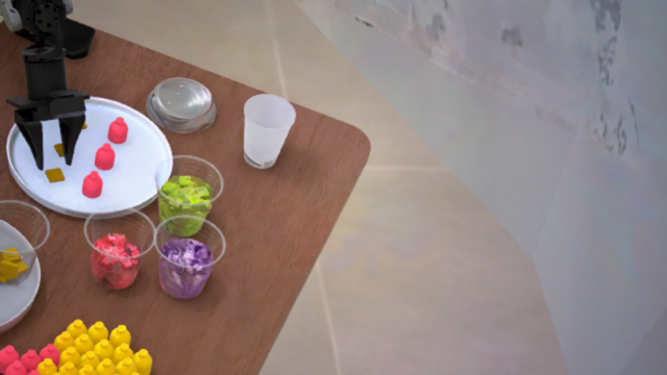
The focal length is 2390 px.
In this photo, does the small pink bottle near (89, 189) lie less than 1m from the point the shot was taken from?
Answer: no
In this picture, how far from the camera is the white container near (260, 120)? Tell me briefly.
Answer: Estimated at 3.51m.
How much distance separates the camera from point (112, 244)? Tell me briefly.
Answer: It's about 3.29m away.
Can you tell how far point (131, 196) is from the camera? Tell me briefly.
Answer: Somewhere near 3.40m.
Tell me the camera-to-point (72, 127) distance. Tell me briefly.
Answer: 3.35m, roughly.
